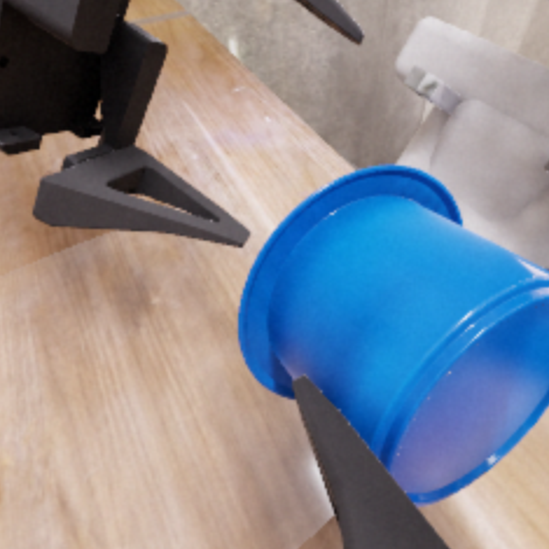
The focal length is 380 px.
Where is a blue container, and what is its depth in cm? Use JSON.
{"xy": [447, 388], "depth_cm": 6.6}
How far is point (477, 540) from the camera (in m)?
0.195
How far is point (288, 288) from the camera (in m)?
0.089
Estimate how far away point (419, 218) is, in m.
0.086
